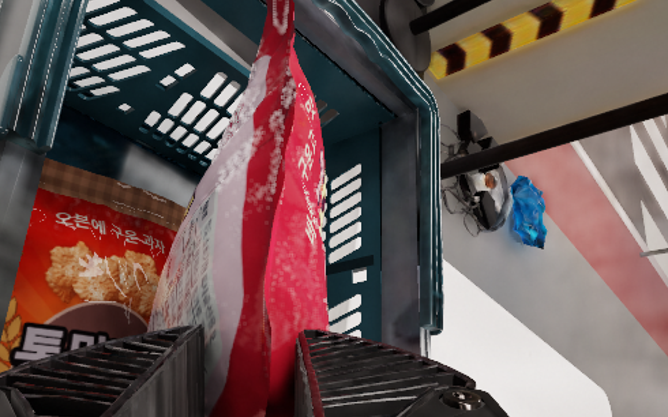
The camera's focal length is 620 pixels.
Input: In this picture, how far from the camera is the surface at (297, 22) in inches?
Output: 10.5 inches
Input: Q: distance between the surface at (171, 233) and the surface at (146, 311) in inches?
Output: 2.0 inches
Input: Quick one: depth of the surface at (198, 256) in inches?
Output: 5.7 inches
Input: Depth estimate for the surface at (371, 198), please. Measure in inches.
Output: 12.7 inches
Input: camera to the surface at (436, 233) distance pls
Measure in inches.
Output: 11.6 inches
